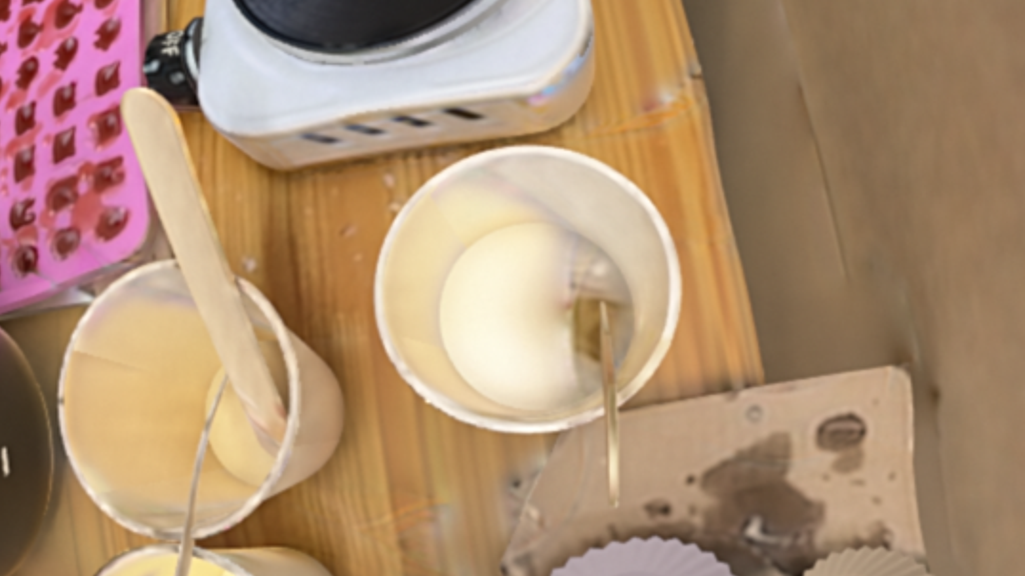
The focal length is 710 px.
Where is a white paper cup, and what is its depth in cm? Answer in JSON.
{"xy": [542, 237], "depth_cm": 24.3}
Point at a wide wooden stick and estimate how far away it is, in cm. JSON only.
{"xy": [176, 193], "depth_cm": 15.5}
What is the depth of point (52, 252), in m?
0.25
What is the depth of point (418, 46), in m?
0.23
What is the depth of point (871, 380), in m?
0.28
